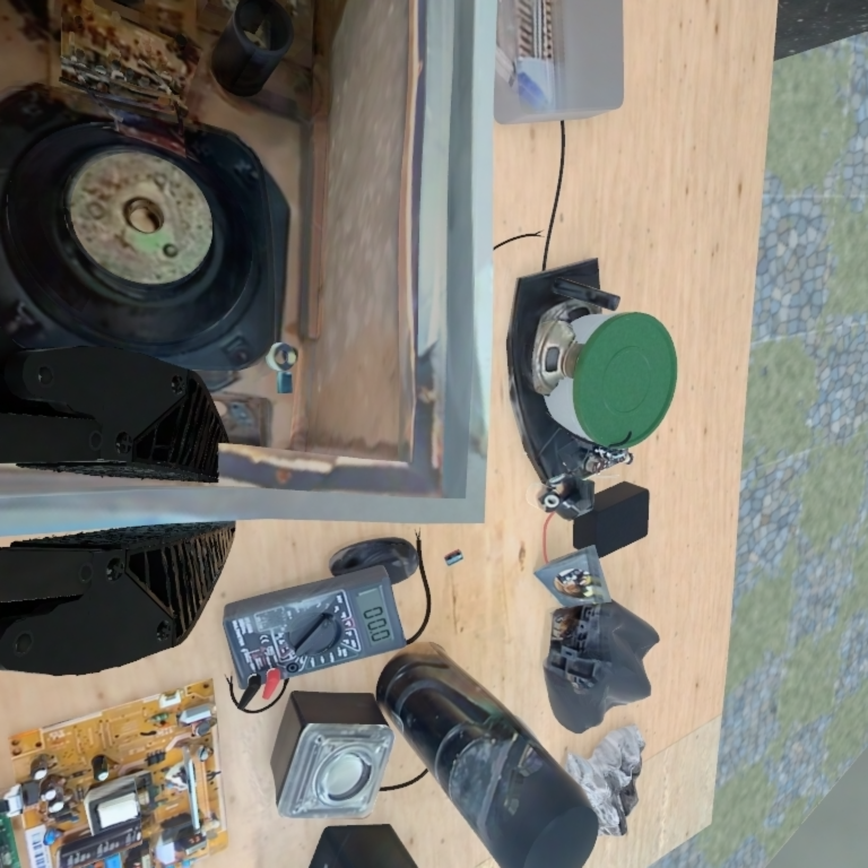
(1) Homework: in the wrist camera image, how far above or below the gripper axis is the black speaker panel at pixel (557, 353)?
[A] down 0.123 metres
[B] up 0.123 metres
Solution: [B] up 0.123 metres
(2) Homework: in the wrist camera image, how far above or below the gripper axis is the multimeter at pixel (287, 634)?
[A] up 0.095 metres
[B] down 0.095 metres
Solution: [B] down 0.095 metres
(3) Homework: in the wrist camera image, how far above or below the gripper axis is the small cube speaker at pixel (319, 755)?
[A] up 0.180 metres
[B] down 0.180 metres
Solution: [B] down 0.180 metres
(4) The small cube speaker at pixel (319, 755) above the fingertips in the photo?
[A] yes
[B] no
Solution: [B] no
